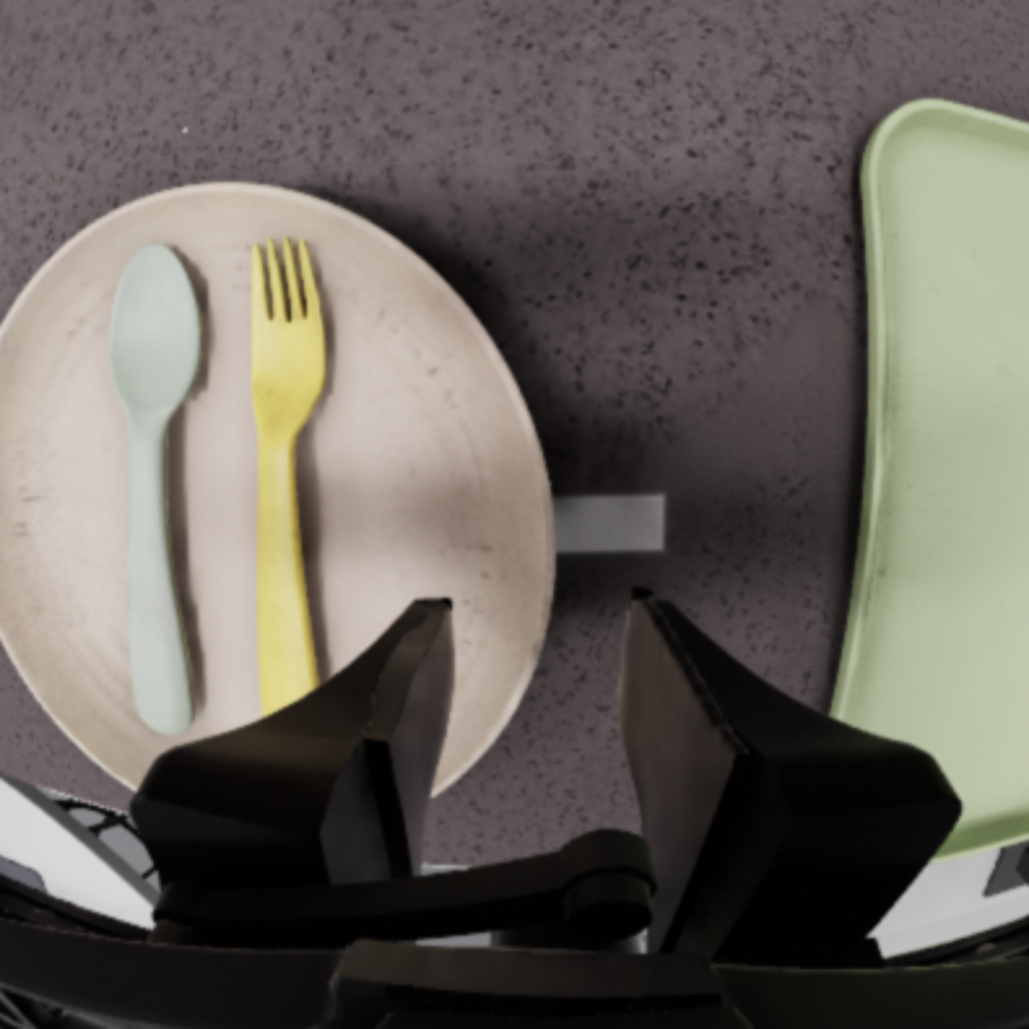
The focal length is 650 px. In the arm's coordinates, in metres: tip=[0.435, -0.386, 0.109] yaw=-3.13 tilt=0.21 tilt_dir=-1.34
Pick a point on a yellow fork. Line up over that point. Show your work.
Yellow fork: at (276, 385)
Going straight down, the gripper lands at: (540, 602)
Offset right in the image ≈ -0.076 m
Offset up in the image ≈ 0.052 m
Image right, in the arm's axes = (cos(yaw), sin(yaw)) = (cos(-3.13), sin(-3.13)) = (-1.000, -0.012)
Image up, in the arm's axes = (-sin(yaw), cos(yaw)) = (0.012, -1.000)
Move = offset right * image right + offset up * image up = -0.076 * (-1.000, -0.012) + 0.052 * (0.012, -1.000) = (0.077, -0.051) m
Goal = tip + move = (0.435, -0.386) + (0.077, -0.051) = (0.512, -0.437) m
Length of the move = sqrt(0.077^2 + (-0.051)^2) = 0.092 m
Already lined up (within 0.02 m)? 0.092 >= 0.02, so no
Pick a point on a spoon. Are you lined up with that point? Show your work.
Spoon: at (154, 307)
Going straight down, the gripper lands at: (540, 602)
Offset right in the image ≈ -0.118 m
Offset up in the image ≈ 0.075 m
Image right, in the arm's axes = (cos(yaw), sin(yaw)) = (cos(-3.13), sin(-3.13)) = (-1.000, -0.012)
Image up, in the arm's axes = (-sin(yaw), cos(yaw)) = (0.012, -1.000)
Move = offset right * image right + offset up * image up = -0.118 * (-1.000, -0.012) + 0.075 * (0.012, -1.000) = (0.119, -0.074) m
Goal = tip + move = (0.435, -0.386) + (0.119, -0.074) = (0.554, -0.460) m
Length of the move = sqrt(0.119^2 + (-0.074)^2) = 0.140 m
Lined up (within 0.02 m)? 0.140 >= 0.02, so no
